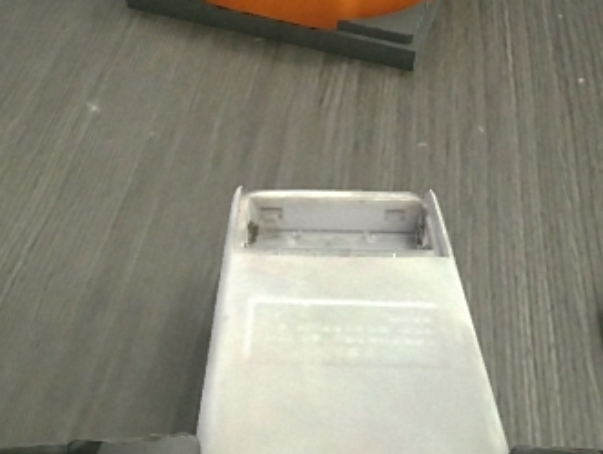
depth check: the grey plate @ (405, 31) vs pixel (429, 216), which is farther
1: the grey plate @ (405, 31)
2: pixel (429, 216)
1
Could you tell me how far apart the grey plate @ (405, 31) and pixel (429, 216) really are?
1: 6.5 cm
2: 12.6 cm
2
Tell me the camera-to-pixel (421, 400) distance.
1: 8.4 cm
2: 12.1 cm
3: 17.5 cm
2
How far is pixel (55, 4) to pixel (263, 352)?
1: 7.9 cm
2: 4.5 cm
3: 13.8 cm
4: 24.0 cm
4
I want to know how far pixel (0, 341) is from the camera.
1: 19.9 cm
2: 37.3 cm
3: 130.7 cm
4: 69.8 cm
1
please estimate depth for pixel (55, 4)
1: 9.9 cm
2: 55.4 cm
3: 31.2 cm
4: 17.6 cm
3
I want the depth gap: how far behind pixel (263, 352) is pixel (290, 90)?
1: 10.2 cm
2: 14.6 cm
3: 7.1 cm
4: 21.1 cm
2
